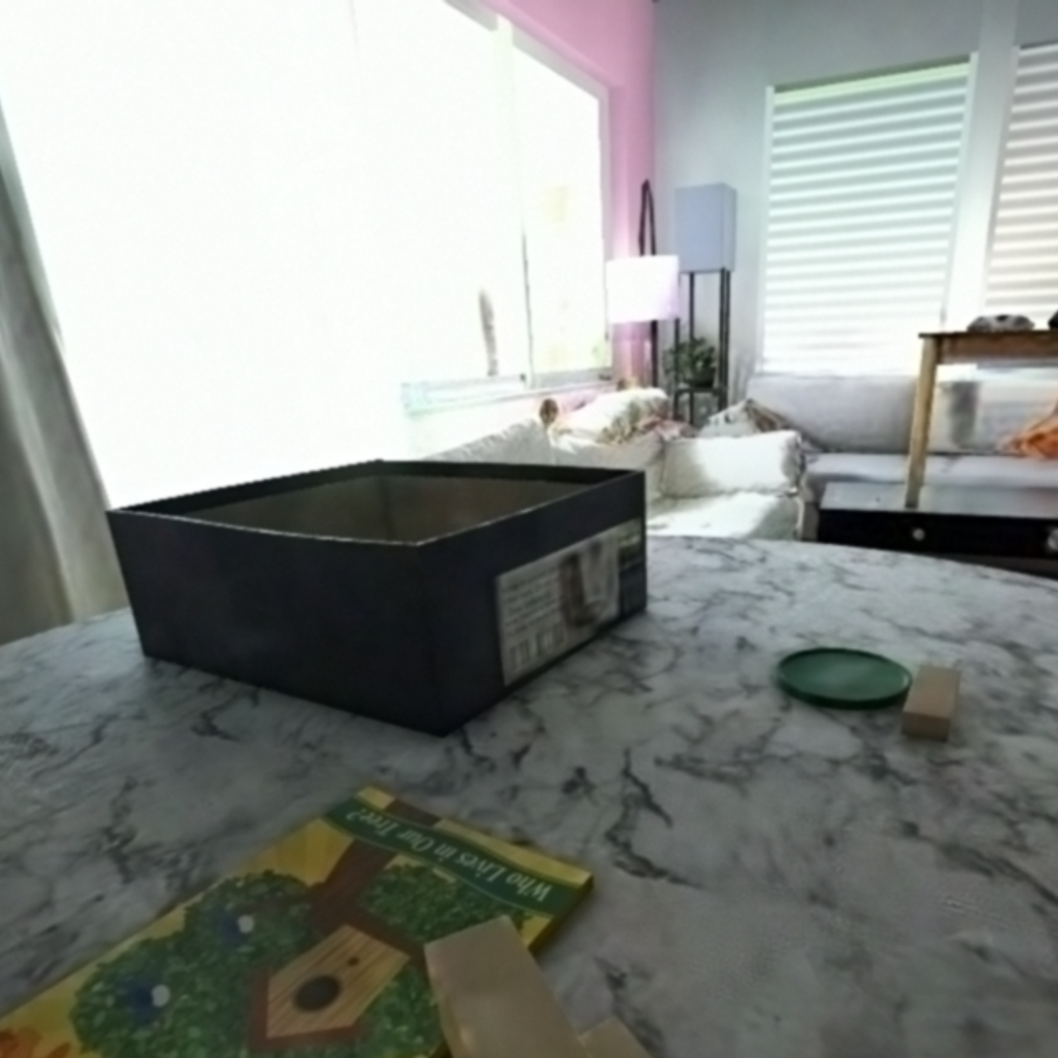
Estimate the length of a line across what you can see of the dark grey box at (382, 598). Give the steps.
True size ≈ 39.3 cm
Edge pixels: (127, 598), (646, 598)
Apparent size = 646 - 127 = 519 px
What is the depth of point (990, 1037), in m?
0.247
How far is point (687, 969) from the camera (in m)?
0.278
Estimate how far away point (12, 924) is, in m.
0.312
